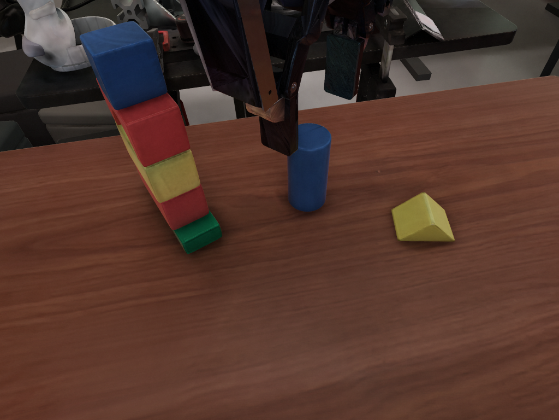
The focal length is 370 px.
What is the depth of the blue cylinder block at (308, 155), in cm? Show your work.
Actual size ≈ 6.6 cm
Opposite edges: (303, 211), (311, 123)
Size in pixels = sqrt((311 - 303)^2 + (211 - 123)^2) = 88 px
Distance from the camera = focal length * actual size / size in pixels = 370 * 6.6 / 88 = 27.8 cm
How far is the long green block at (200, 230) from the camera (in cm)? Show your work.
Actual size ≈ 2.9 cm
Opposite edges: (179, 242), (218, 222)
Size in pixels = sqrt((218 - 179)^2 + (242 - 222)^2) = 44 px
Distance from the camera = focal length * actual size / size in pixels = 370 * 2.9 / 44 = 24.4 cm
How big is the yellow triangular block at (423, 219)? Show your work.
Actual size ≈ 4.0 cm
Opposite edges: (394, 226), (446, 215)
Size in pixels = sqrt((446 - 394)^2 + (226 - 215)^2) = 53 px
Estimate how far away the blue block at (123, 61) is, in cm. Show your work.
Actual size ≈ 4.1 cm
Opposite edges: (111, 25), (138, 103)
Size in pixels = sqrt((138 - 111)^2 + (103 - 25)^2) = 83 px
Distance from the camera = focal length * actual size / size in pixels = 370 * 4.1 / 83 = 18.3 cm
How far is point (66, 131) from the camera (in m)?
1.47
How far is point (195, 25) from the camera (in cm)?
14.1
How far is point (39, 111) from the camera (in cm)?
141.8
